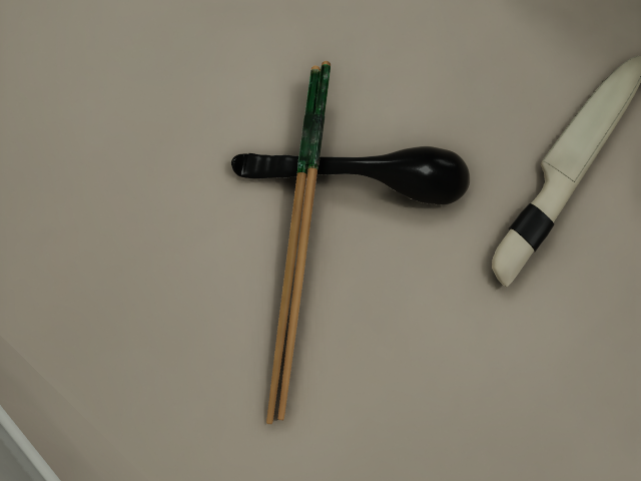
Input: Work out how far the black spoon @ [445, 170] is from the camera's viewpoint. Reply in plain English.
Output: That's 38.2 centimetres.
Input: Work out how far the wooden chopsticks @ [315, 104] is from the camera's viewpoint. Reply in plain English.
Output: That's 39.6 centimetres.
Input: Work out how far point [405, 265] is from the camera's viewpoint. Reply in plain English.
Output: That's 39.0 centimetres.
Input: Work out how far point [99, 28] is from the camera's viewpoint. Reply in plain English.
Output: That's 43.5 centimetres.
